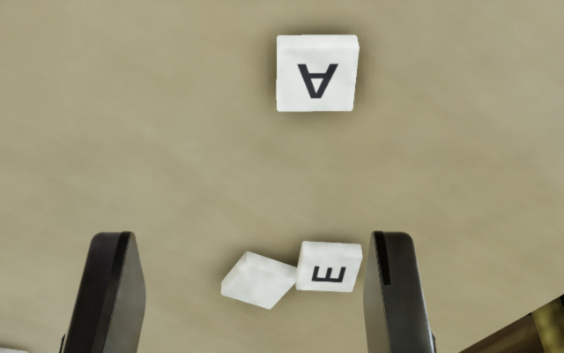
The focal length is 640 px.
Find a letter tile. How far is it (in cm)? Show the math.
Position in the image: (326, 80)
Endpoints: (276, 73), (356, 73)
Span in the image = 356 - 276 = 80 px
Real span ≈ 1.9 cm
Distance = focal length * real span / span in the image = 640 * 1.9 / 80 = 15.2 cm
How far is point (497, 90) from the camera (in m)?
0.163
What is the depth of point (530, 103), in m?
0.166
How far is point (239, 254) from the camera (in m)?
0.207
